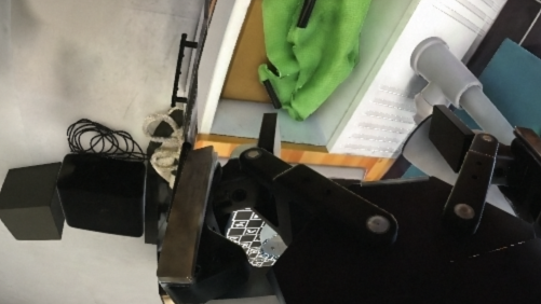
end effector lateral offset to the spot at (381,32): 6.2 cm right
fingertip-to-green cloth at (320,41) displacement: 0.3 cm left; 0.1 cm up; 19.5 cm forward
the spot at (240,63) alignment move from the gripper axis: 9.8 cm left; 2.1 cm down
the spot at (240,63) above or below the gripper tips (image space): above
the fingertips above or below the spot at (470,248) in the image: above
